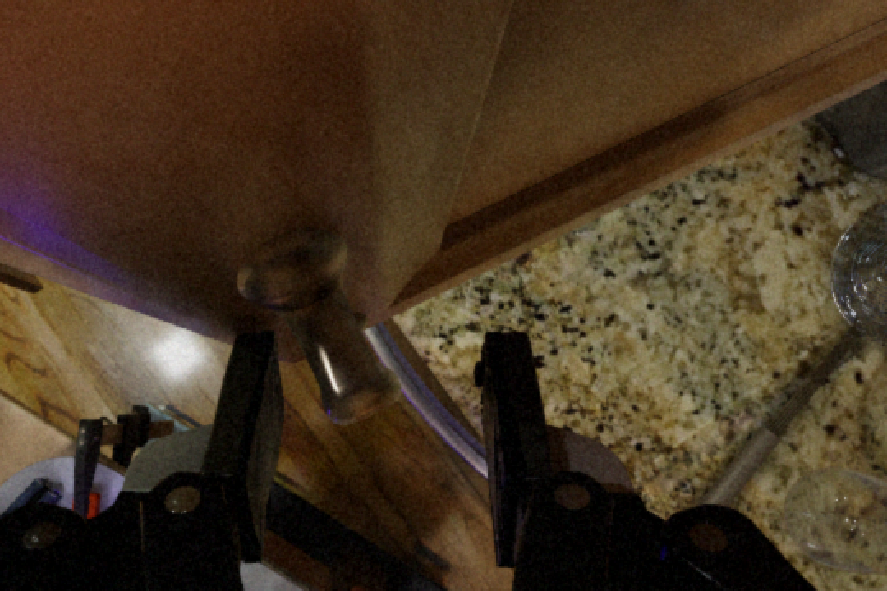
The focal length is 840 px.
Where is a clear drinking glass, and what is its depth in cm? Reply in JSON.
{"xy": [823, 513], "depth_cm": 65.8}
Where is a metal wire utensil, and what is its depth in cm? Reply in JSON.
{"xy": [726, 486], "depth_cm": 72.1}
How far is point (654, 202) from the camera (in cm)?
77.7
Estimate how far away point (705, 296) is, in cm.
76.5
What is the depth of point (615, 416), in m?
0.751
